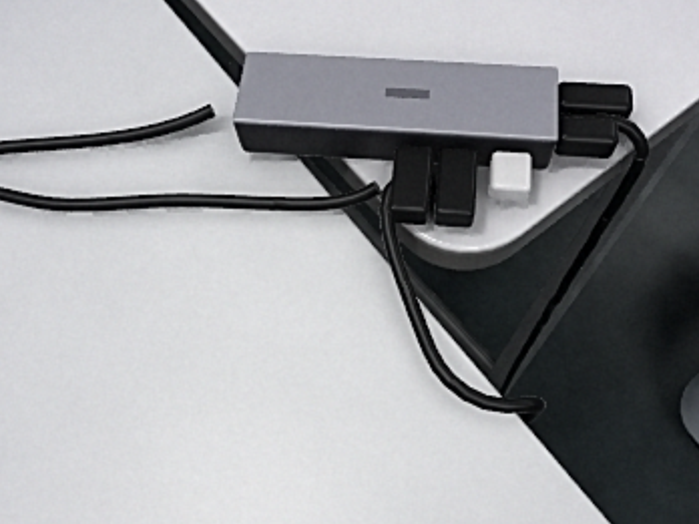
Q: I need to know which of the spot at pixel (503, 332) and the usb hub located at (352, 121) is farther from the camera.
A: spot at pixel (503, 332)
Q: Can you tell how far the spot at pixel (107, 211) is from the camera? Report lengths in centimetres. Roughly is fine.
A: 26
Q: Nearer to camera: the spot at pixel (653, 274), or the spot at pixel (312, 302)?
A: spot at pixel (312, 302)
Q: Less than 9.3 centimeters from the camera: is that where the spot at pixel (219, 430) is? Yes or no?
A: No
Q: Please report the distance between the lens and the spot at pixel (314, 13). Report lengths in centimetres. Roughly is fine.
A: 30
